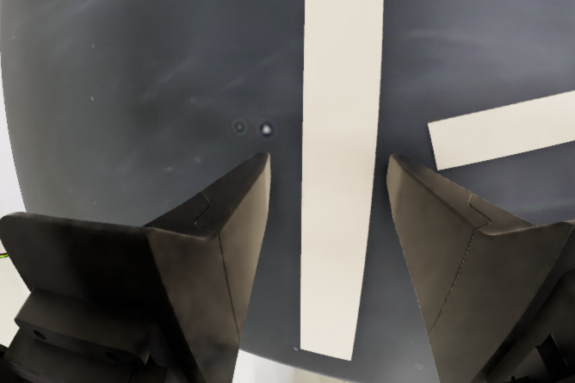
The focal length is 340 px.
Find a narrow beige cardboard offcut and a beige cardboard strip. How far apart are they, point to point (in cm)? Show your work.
Narrow beige cardboard offcut: pixel (466, 147), depth ≈ 10.5 cm
Beige cardboard strip: pixel (341, 58), depth ≈ 11.1 cm
Gap across the image ≈ 5.0 cm
Depth gap = 11.1 − 10.5 = 0.6 cm
Straight-line distance = √(gap across the image² + depth gap²) = √(5.0² + 0.6²) = 5.0 cm
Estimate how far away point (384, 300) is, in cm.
13.3
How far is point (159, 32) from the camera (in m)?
0.133
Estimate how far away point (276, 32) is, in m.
0.117
